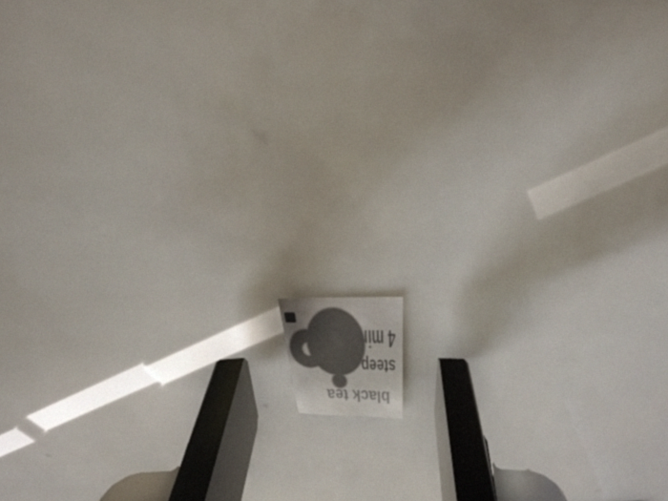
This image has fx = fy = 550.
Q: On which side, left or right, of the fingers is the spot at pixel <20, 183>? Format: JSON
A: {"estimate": "left"}
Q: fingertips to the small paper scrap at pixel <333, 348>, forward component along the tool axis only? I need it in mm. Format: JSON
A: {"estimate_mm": 7}
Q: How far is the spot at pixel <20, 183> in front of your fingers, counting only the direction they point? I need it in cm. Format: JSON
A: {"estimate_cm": 0.8}
